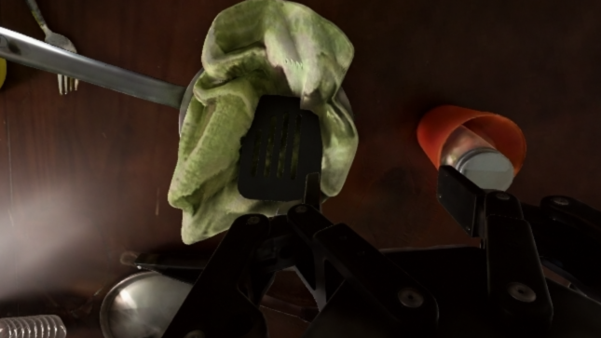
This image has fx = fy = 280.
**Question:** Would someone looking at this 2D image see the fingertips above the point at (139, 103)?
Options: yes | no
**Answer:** no

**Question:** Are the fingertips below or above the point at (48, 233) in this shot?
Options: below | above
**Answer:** above

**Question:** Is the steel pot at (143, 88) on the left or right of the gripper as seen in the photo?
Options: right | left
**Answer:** left

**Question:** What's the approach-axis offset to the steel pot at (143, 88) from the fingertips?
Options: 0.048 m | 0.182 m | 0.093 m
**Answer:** 0.093 m

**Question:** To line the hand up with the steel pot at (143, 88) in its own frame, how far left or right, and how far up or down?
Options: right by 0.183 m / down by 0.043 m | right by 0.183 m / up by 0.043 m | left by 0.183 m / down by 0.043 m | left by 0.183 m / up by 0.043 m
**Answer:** left by 0.183 m / up by 0.043 m

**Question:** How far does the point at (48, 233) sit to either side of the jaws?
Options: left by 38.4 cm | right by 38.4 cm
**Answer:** left by 38.4 cm

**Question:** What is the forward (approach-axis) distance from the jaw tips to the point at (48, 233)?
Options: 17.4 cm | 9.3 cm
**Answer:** 17.4 cm

